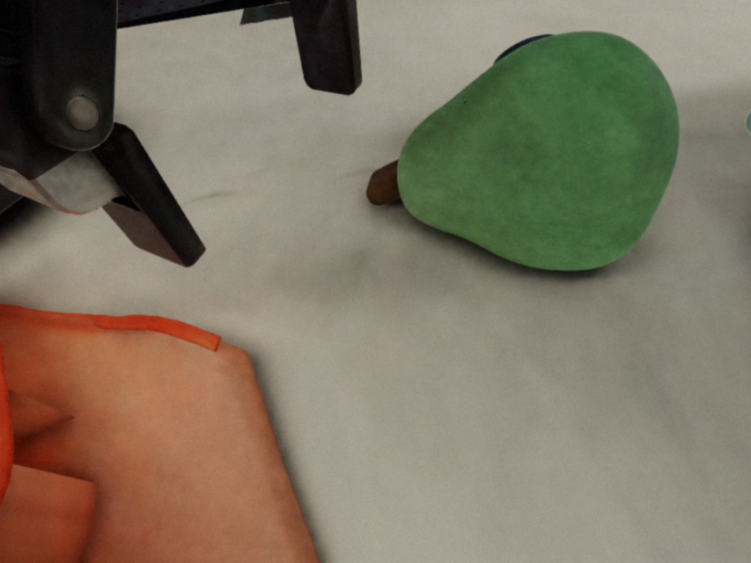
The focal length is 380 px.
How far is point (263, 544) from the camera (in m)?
0.092
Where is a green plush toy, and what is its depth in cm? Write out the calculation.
Location: (537, 136)
Edges: (449, 100), (665, 189)
Span in pixels = sqrt((665 - 449)^2 + (189 - 100)^2) = 234 px
Real span: about 6.3 cm
Depth = focal length * real span / span in pixels = 380 * 6.3 / 234 = 10.2 cm
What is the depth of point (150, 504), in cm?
10.2
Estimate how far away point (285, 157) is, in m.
0.190
